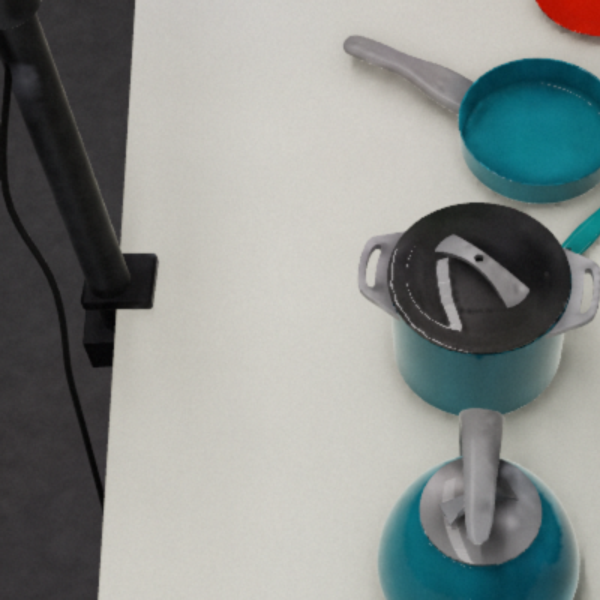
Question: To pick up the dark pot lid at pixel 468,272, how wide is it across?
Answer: approx. 11cm

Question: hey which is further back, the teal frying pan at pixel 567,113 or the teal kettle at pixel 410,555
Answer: the teal frying pan

